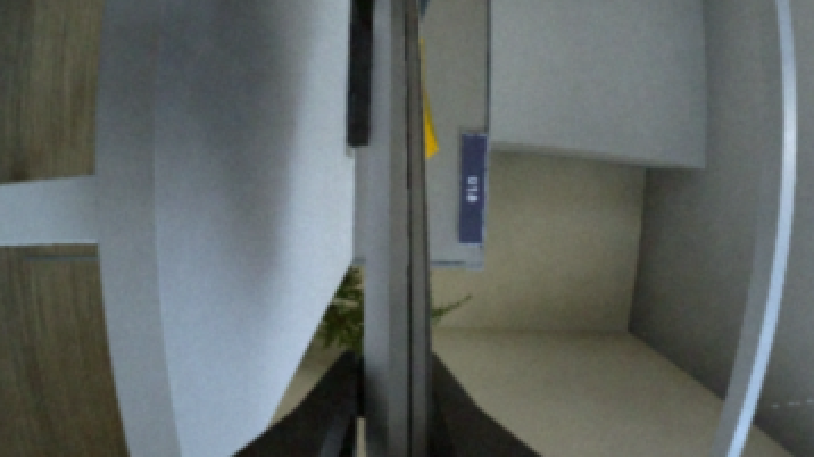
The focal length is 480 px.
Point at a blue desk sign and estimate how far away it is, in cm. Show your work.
Pixel: (474, 198)
Opposite edges: (470, 245), (475, 134)
Size in pixels = √((475 - 470)² + (245 - 134)²) = 111 px
Actual size ≈ 22.3 cm
Distance from the camera = focal length · actual size / size in pixels = 480 · 22.3 / 111 = 96.4 cm
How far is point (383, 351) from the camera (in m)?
0.085
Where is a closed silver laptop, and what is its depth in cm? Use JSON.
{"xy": [405, 428], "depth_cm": 7.9}
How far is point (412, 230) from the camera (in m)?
0.091
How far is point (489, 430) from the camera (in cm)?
7.2
